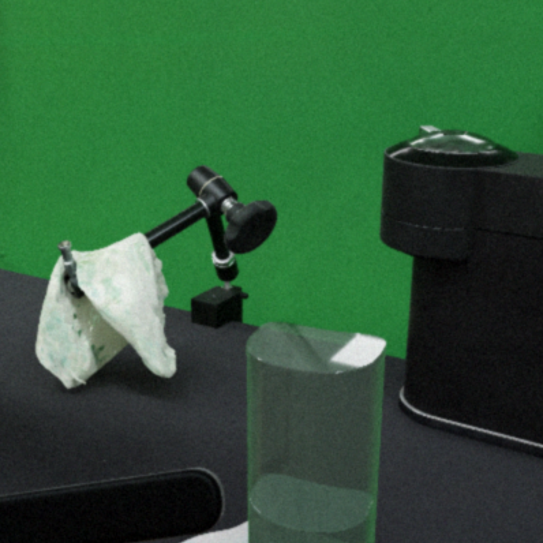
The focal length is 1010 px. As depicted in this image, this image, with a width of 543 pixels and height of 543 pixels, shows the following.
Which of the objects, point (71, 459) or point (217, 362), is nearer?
point (71, 459)

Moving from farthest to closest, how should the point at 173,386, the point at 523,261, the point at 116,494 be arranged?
1. the point at 173,386
2. the point at 523,261
3. the point at 116,494

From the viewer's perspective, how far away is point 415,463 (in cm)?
104.3

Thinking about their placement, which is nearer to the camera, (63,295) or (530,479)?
(530,479)

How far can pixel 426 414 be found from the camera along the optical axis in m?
1.12

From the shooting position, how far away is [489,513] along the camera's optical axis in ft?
3.14

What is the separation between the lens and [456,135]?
3.448ft

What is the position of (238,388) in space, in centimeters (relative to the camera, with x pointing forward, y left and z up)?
(120.2, 4.0, -13.9)

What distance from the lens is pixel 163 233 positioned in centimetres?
117.5

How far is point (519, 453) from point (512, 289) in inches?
6.99

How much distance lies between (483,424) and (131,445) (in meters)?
0.38

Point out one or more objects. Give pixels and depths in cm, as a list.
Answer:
- white cloth [127,294]: 112.2 cm
- clear water tank [332,452]: 71.8 cm

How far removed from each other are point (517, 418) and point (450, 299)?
14.1 centimetres

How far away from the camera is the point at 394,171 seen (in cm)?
104.6

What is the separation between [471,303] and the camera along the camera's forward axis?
1.05 meters

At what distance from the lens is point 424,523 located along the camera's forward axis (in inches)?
36.93

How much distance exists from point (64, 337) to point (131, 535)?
70.7 cm

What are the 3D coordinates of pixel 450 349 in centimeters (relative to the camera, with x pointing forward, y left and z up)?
(107.8, -18.9, -8.3)
